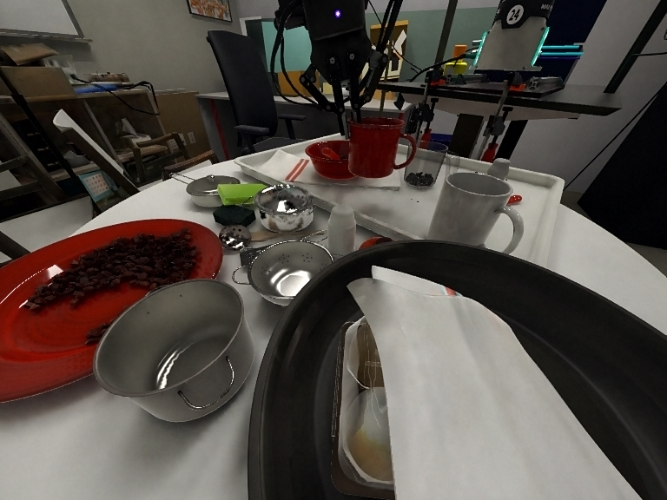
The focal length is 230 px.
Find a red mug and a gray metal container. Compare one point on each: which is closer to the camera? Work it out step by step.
Red mug: pixel (379, 159), depth ≈ 36.3 cm
Gray metal container: pixel (175, 332), depth ≈ 22.3 cm
Depths: 22.3 < 36.3
Closer: gray metal container
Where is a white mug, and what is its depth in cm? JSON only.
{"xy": [473, 214], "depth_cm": 29.0}
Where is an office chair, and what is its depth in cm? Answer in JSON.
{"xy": [246, 83], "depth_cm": 155.8}
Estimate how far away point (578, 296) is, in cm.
21.8
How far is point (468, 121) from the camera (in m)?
0.686
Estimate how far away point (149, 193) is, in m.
0.495
